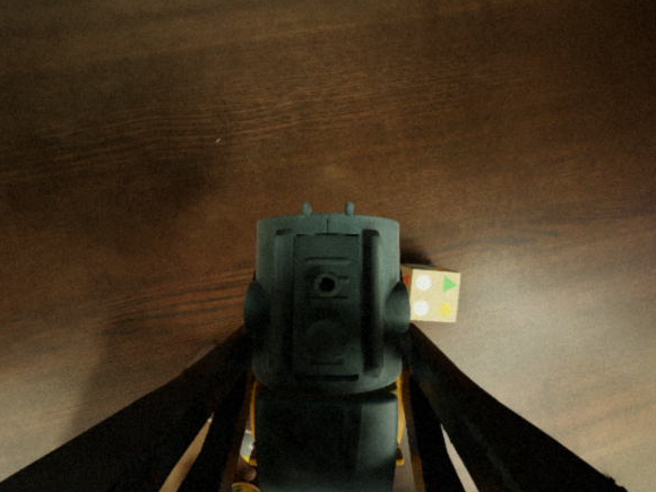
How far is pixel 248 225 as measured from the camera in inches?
11.46

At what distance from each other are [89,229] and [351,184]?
0.887 feet

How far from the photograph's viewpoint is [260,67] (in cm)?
28.1

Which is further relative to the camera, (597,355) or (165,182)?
(597,355)

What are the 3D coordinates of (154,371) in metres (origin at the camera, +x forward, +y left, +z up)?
(0.293, 0.181, -0.130)

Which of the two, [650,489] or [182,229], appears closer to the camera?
[182,229]

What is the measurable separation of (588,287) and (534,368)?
0.394 ft

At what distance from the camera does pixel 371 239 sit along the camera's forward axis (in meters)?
0.07

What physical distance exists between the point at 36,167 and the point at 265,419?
0.35m

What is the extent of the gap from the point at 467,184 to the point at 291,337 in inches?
12.09

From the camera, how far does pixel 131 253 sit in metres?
0.28

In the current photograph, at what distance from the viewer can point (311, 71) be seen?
28.6 centimetres

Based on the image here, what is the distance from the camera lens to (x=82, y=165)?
0.27 meters

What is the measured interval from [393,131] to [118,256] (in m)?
0.32

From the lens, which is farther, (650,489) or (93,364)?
(650,489)

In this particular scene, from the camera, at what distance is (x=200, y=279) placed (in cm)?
29.0

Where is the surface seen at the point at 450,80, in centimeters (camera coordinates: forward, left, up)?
(30.0, -14.0, 18.8)

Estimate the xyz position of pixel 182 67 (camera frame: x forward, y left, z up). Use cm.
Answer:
(27.5, 14.8, 18.3)

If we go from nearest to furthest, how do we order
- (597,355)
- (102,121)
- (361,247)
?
(361,247) < (102,121) < (597,355)

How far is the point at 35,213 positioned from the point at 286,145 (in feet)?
0.84

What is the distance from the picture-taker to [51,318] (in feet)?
0.92

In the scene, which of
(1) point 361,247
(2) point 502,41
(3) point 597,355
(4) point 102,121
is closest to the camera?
(1) point 361,247

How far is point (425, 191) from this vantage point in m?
0.31
